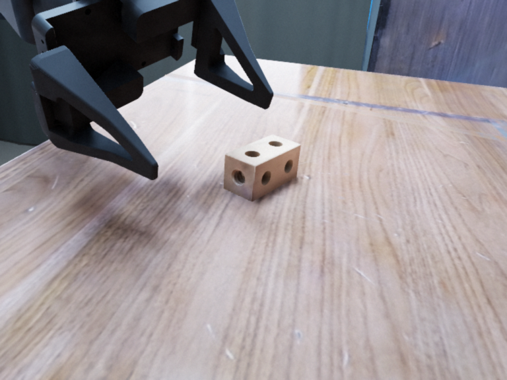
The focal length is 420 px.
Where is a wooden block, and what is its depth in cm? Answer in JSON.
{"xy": [246, 169], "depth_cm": 30.6}
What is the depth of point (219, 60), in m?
0.311
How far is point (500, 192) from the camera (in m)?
0.357
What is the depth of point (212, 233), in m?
0.275
